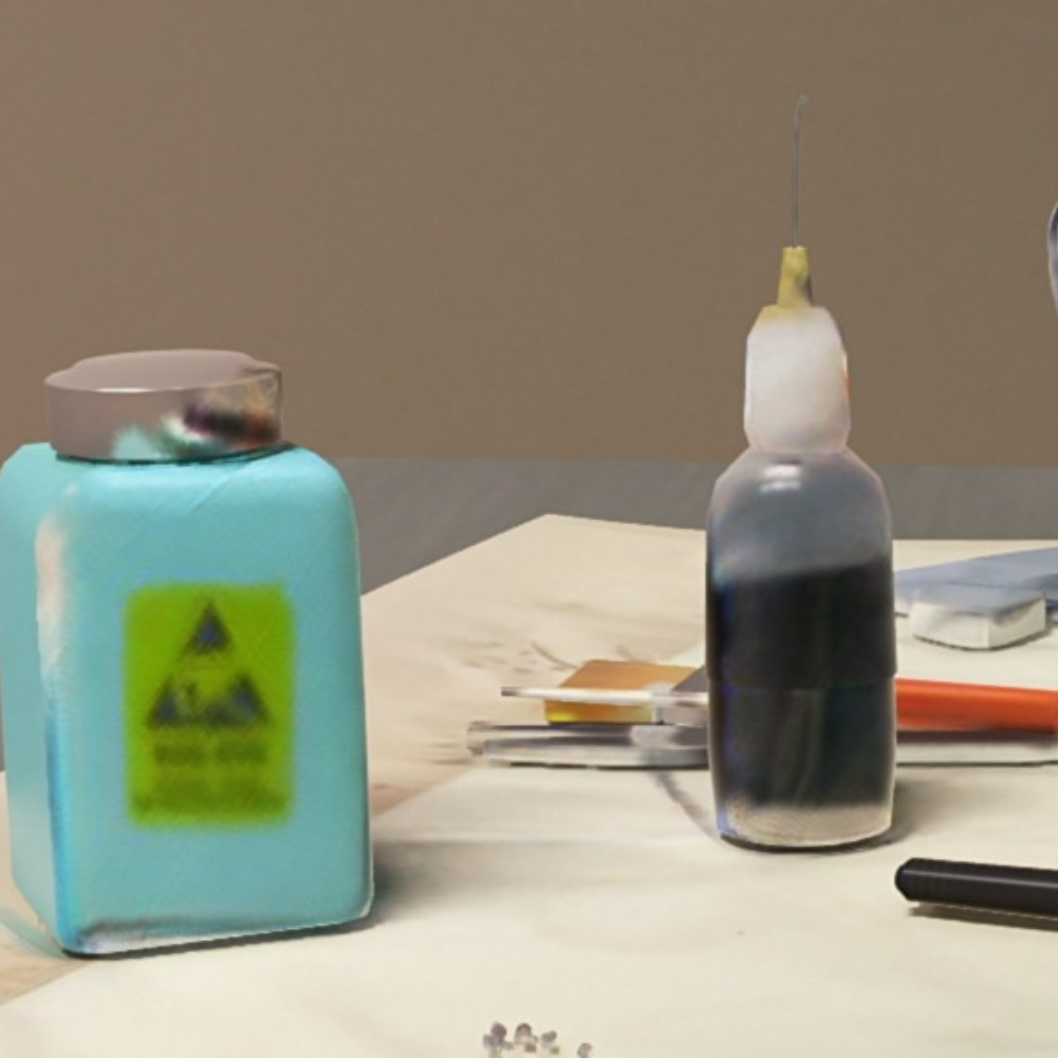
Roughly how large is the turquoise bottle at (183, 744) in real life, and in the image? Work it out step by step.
True span ≈ 8.2 cm
Edge pixels: (171, 465), (192, 942)
Span in pixels = √((192 − 171)² + (942 − 465)²) = 477 px
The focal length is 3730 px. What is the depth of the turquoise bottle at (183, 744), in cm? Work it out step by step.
Distance from the camera = focal length × true span ÷ span in pixels = 3730 × 8.2 ÷ 477 = 64.1 cm
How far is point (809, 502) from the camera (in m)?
0.682
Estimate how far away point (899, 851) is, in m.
0.693
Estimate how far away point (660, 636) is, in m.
0.898
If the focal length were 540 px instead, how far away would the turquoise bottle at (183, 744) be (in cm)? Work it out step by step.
Distance from the camera = focal length × true span ÷ span in pixels = 540 × 8.2 ÷ 477 = 9.3 cm
